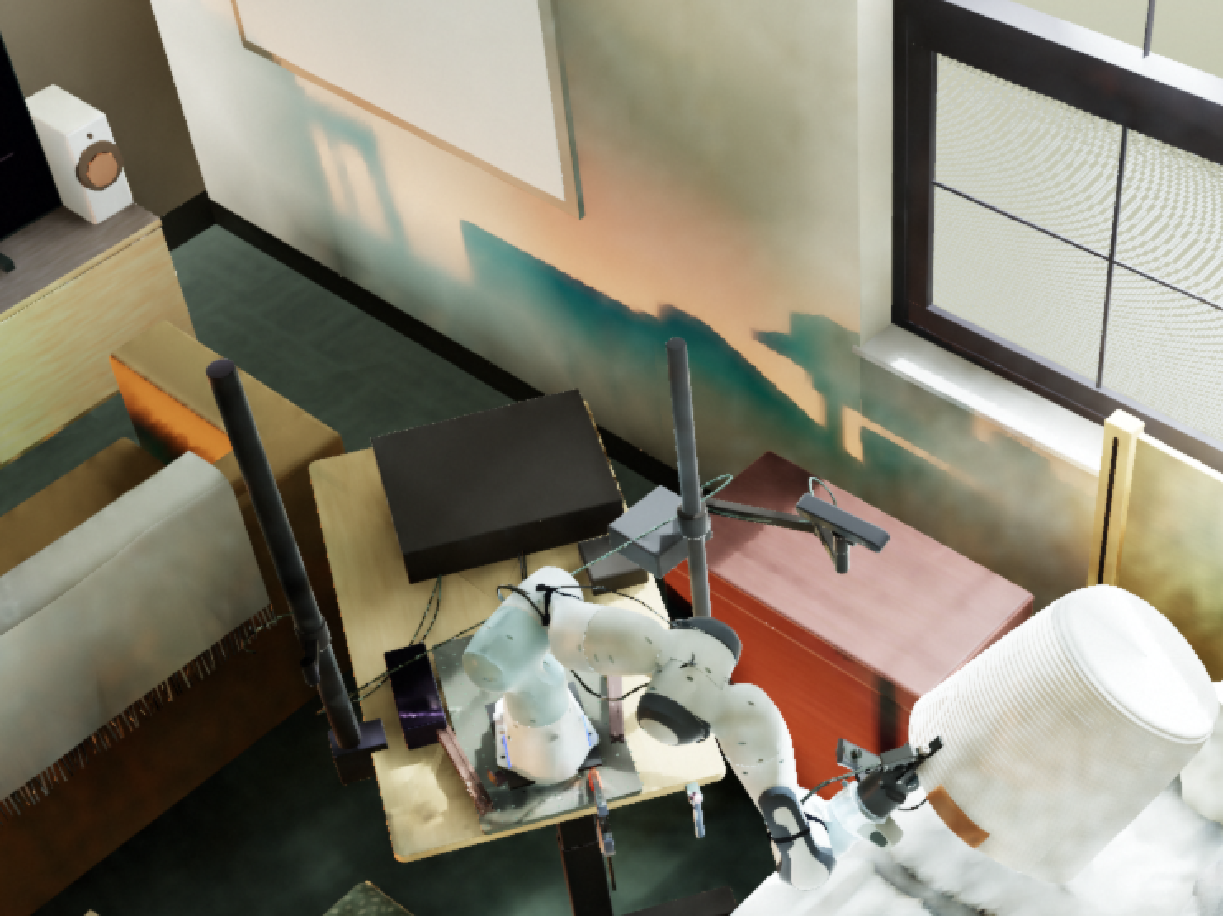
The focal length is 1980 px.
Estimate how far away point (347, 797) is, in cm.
453.9
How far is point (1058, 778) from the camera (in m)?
3.173
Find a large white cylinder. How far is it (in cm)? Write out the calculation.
Location: (1055, 748)
Edge pixels: (953, 831), (1166, 619)
Size in the image = sqrt((1166 - 953)**2 + (831 - 619)**2) = 301 px
Actual size ~ 52.0 cm
Depth = focal length * actual size / size in the image = 1980 * 52.0 / 301 = 342.1 cm
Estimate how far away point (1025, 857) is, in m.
3.253
